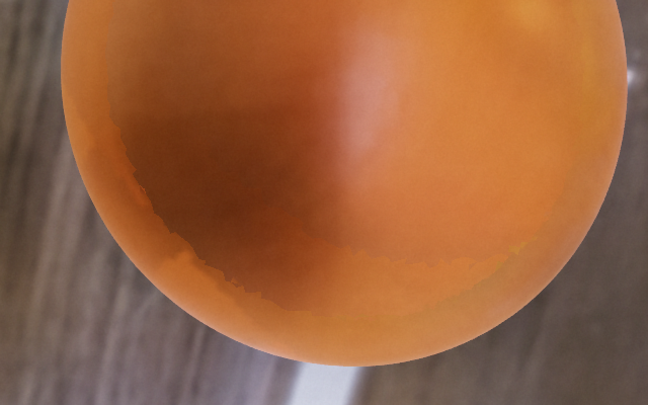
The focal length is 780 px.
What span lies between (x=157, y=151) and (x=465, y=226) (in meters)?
0.033

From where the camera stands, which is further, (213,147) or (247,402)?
(247,402)

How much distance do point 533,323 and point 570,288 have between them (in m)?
0.010

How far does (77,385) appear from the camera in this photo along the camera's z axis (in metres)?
0.154

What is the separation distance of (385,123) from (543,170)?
0.019 metres

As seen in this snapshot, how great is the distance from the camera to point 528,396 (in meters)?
0.154

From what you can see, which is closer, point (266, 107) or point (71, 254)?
point (266, 107)

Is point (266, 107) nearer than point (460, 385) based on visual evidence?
Yes

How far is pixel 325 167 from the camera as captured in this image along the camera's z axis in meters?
0.077

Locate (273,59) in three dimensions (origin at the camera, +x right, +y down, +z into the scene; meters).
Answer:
(-0.005, -0.014, 0.075)

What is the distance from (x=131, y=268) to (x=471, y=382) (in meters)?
0.071

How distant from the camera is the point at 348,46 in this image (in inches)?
2.93

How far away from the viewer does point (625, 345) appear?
15.2 cm

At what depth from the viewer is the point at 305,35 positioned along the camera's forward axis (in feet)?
0.245

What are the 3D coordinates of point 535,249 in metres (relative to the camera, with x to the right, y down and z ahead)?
(0.024, 0.005, 0.088)

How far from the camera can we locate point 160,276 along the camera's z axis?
0.312ft

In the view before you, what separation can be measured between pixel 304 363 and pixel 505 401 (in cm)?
4.1

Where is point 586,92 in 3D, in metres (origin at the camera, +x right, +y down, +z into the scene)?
(0.029, -0.012, 0.084)

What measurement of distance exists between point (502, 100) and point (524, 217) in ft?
0.045

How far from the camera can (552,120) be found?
81mm

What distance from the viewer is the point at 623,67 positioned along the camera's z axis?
9.3 cm
